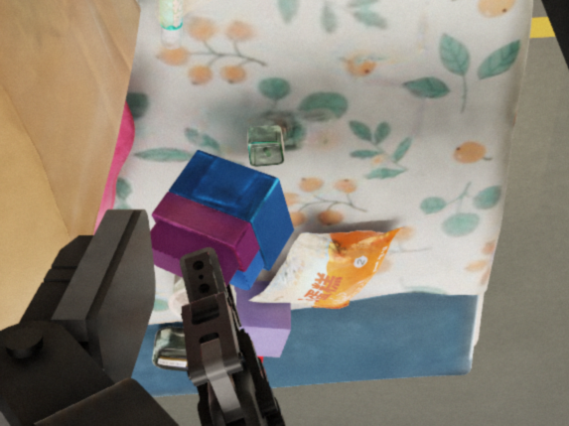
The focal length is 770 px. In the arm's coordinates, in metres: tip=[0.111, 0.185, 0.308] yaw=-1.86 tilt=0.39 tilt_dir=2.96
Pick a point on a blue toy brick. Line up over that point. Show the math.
Blue toy brick: at (217, 186)
Spot straight below the gripper: above the picture
Gap right in the picture ~ -0.063 m
Gap up in the picture ~ -0.240 m
Picture right, in the arm's axes = (cos(yaw), sin(yaw)) = (cos(-1.86), sin(-1.86)) = (-0.285, -0.958)
Picture up, in the arm's axes = (-sin(yaw), cos(yaw)) = (0.958, -0.285)
Move = gap right * picture right + gap up * picture up = -0.063 * (-0.285, -0.958) + (-0.240) * (0.958, -0.285) = (-0.212, 0.129) m
New position = tip + move = (0.111, 0.185) + (-0.212, 0.129) = (-0.101, 0.314) m
Length of the move = sqrt((-0.212)**2 + 0.129**2) = 0.248 m
Lined up before the move (within 0.02 m)? 0.248 >= 0.02, so no
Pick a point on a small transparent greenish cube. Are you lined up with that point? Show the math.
Small transparent greenish cube: at (260, 152)
Spot straight below the gripper: above the picture
Gap right in the picture ~ -0.038 m
Gap up in the picture ~ -0.275 m
Picture right, in the arm's axes = (cos(yaw), sin(yaw)) = (cos(-1.86), sin(-1.86)) = (-0.285, -0.958)
Picture up, in the arm's axes = (-sin(yaw), cos(yaw)) = (0.958, -0.285)
Move = gap right * picture right + gap up * picture up = -0.038 * (-0.285, -0.958) + (-0.275) * (0.958, -0.285) = (-0.253, 0.115) m
New position = tip + move = (0.111, 0.185) + (-0.253, 0.115) = (-0.142, 0.300) m
Length of the move = sqrt((-0.253)**2 + 0.115**2) = 0.278 m
Lined up (within 0.02 m)? 0.278 >= 0.02, so no
